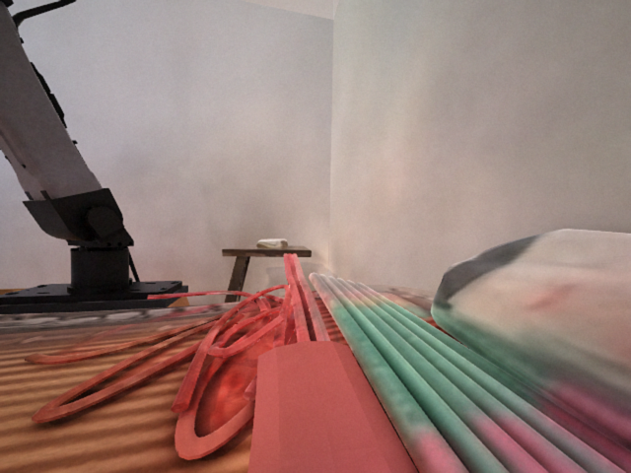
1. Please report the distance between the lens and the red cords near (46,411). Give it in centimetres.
Roughly 9.5 cm from the viewpoint.
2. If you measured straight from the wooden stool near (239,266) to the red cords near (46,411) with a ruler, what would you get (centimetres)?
It comes to 61.4 cm.
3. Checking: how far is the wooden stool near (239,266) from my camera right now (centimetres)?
Estimated at 69.4 cm.
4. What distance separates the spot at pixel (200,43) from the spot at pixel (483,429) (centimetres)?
Roughly 132.5 cm in a straight line.
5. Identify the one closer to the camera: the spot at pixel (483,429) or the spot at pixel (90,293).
It looks like the spot at pixel (483,429) is nearer.
